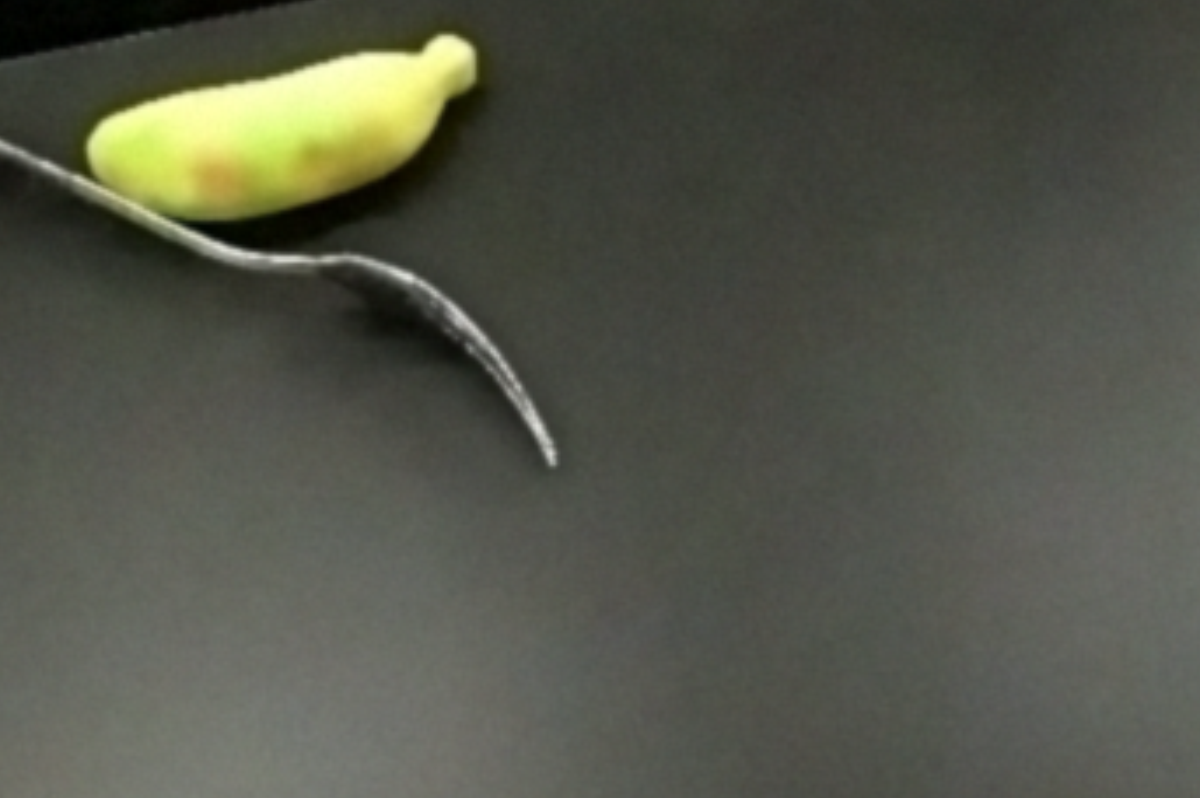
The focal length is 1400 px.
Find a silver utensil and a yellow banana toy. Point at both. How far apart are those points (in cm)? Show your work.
Silver utensil: pixel (390, 295), depth ≈ 31.4 cm
Yellow banana toy: pixel (152, 162), depth ≈ 31.7 cm
Difference in the image plane ≈ 6.2 cm
Depth difference = 31.7 − 31.4 = 0.3 cm
Total distance = √(difference in the image plane² + depth difference²) = √(6.2² + 0.3²) = 6.2 cm
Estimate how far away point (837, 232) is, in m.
0.335
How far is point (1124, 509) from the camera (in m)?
0.298
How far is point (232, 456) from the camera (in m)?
0.303
